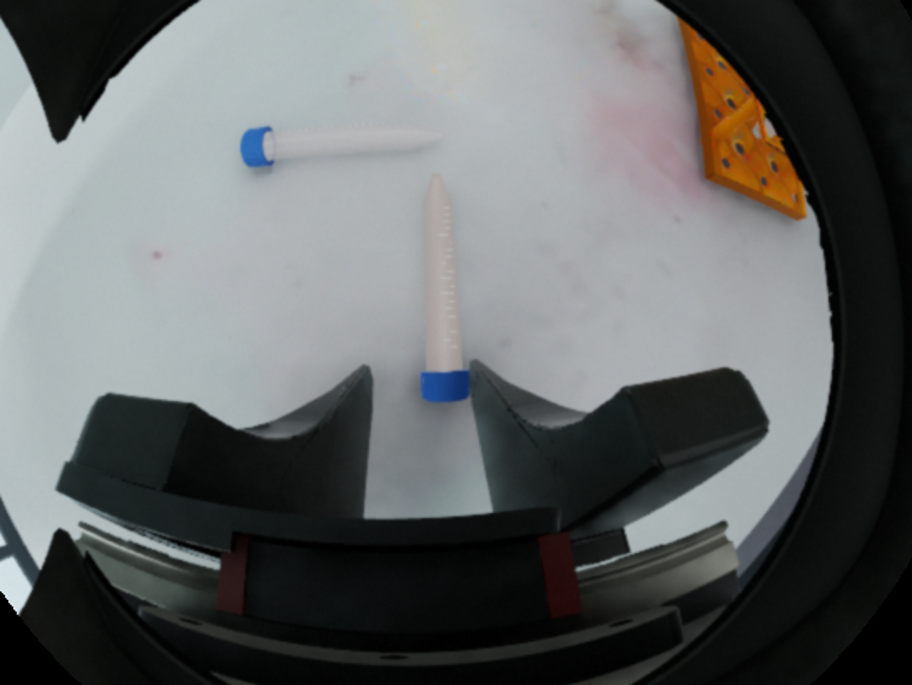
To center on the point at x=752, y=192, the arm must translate right.
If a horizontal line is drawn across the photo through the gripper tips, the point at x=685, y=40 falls above it.
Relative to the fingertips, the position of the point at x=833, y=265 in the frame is higher.
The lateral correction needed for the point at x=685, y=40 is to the right.
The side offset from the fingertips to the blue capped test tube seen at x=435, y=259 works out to 0.9cm right.
